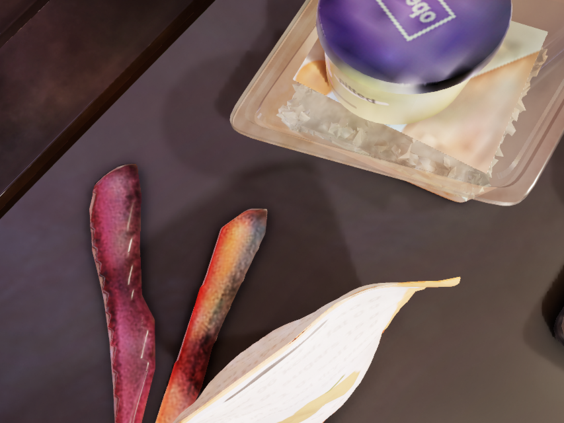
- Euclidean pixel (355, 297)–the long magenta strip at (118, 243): 9.2 inches.
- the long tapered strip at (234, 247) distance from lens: 16.9 inches.
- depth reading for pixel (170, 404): 15.9 inches.
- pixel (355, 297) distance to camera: 9.7 inches.
